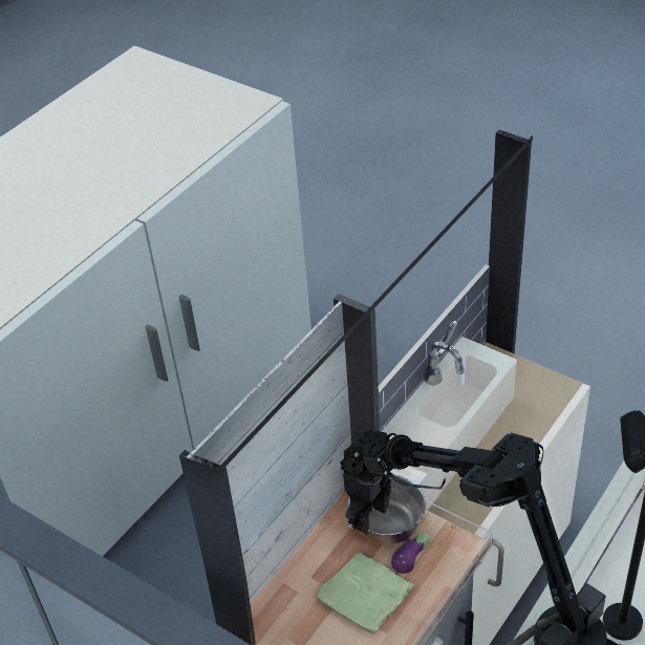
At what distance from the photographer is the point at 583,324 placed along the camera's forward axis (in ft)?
9.379

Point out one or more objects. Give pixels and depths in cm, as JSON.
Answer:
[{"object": "green cloth", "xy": [363, 601], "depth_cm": 171.3}]

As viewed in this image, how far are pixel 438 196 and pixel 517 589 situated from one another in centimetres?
134.7

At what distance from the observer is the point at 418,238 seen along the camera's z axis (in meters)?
3.133

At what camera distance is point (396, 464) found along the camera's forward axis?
1554 mm

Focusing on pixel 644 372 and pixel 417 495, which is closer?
pixel 417 495

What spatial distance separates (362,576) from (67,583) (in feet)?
1.490

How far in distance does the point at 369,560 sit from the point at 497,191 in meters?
0.654

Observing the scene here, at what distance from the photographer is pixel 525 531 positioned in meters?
2.112

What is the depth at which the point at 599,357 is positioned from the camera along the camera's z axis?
277.6 cm

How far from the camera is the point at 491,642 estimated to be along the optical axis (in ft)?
7.350

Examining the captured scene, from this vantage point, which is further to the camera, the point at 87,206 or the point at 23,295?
the point at 87,206

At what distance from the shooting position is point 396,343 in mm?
2851

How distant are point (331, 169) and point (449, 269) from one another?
0.545 m

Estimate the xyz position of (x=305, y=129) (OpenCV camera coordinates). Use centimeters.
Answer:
(-4.9, -57.7, 352.8)

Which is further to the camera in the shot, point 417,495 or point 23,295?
point 23,295

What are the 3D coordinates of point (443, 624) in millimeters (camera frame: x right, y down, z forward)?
(189, 473, 1811)

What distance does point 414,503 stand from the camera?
182.9 cm
